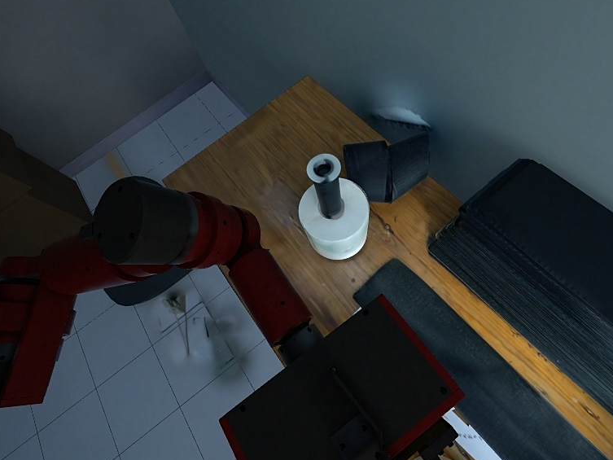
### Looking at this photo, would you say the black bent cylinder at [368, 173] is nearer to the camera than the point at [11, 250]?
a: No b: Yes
b

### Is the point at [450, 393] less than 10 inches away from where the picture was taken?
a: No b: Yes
b

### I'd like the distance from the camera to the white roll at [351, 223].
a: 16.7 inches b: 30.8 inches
a

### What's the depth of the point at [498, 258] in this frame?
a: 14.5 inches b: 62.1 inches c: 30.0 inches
a

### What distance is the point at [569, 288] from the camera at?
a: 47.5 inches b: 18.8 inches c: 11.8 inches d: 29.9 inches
c

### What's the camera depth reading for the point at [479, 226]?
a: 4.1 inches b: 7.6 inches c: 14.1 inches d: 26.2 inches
c

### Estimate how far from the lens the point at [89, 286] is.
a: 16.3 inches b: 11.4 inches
b

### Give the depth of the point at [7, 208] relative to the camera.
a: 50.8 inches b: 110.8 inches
a

